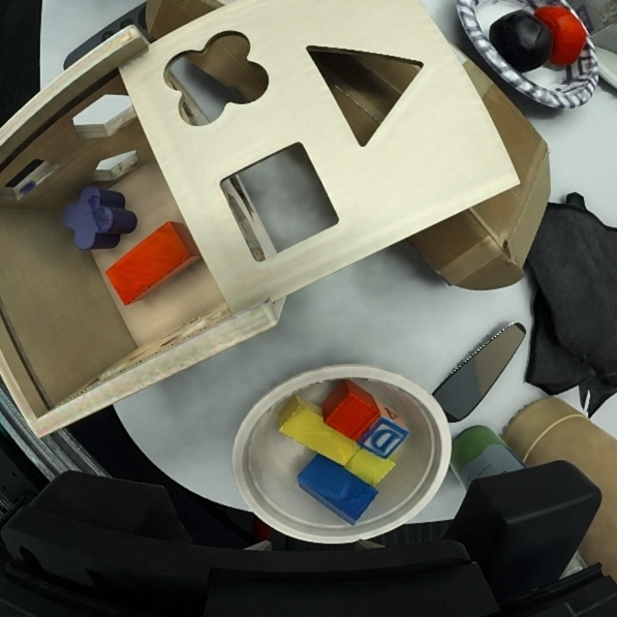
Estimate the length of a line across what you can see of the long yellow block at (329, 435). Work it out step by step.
Real span ~ 6.7 cm
Opposite edges: (281, 409), (357, 451)
Apparent span = sqrt((357 - 281)**2 + (451 - 409)**2) = 87 px
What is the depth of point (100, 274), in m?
0.244
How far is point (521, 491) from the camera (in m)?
0.038
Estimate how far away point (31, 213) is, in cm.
18.2
